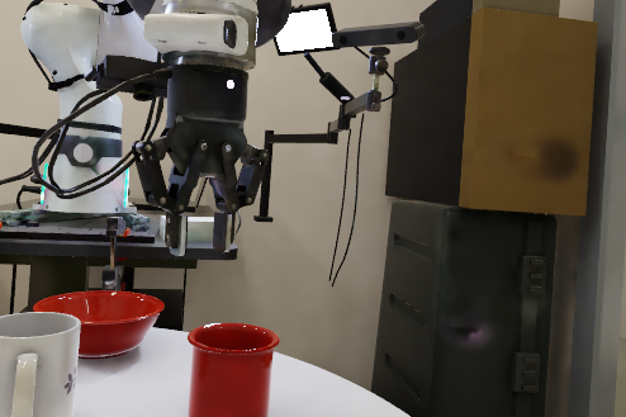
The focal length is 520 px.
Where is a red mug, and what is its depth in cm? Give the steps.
Pixel: (240, 401)
Endpoints: (190, 378), (271, 378)
Size in pixels = 271 − 190 = 81 px
Actual size ≈ 7.8 cm
Distance = focal length × actual size ÷ size in pixels = 520 × 7.8 ÷ 81 = 50.1 cm
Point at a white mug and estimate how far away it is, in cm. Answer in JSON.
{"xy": [31, 377], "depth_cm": 41.0}
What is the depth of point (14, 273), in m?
1.38
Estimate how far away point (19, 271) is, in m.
1.94
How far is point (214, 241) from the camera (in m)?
0.51
